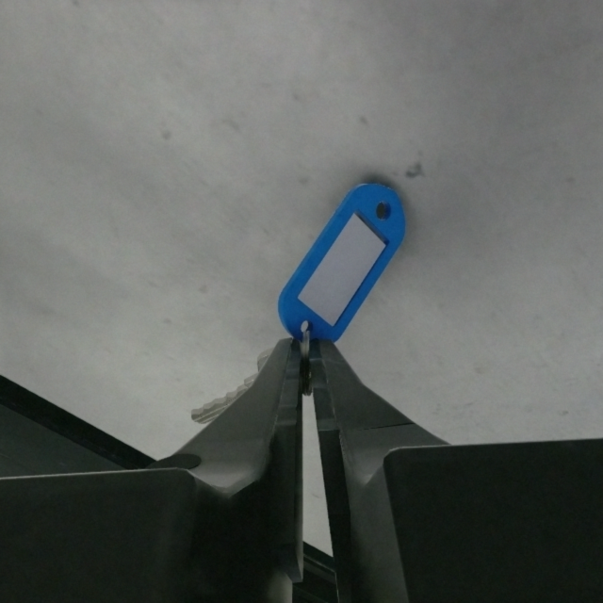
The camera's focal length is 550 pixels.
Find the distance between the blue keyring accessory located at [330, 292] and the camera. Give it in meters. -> 0.148m
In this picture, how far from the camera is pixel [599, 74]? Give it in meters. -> 0.124m
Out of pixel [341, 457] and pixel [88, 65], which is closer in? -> pixel [341, 457]
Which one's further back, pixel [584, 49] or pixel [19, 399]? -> pixel [19, 399]
